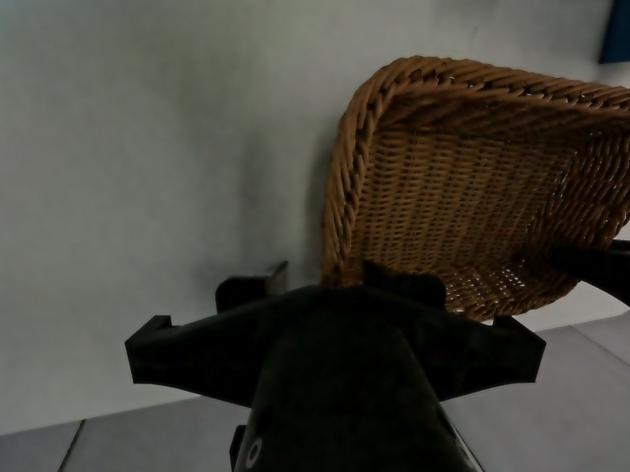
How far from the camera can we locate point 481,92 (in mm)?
118

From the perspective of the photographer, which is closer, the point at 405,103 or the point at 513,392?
the point at 405,103

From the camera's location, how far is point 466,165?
0.205m

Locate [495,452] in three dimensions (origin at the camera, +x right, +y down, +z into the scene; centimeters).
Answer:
(20.7, 24.9, 27.2)

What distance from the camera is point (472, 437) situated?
11.10 inches

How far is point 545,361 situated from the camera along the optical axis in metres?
0.398

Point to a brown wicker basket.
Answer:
[587, 183]

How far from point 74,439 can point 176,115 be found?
32.2 centimetres

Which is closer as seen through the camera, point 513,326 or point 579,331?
point 513,326

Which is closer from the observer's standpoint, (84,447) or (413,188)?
(413,188)

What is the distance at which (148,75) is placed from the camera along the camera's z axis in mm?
128

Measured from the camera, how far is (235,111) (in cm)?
14.8

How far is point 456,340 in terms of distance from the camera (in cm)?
9.5

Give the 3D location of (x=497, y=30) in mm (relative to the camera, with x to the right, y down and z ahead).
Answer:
(129, -145, 167)

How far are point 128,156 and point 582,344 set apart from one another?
0.733 metres

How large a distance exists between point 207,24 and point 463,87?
0.443 ft

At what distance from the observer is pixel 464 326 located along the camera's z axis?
90 millimetres

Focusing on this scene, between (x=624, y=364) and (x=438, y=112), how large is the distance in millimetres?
623
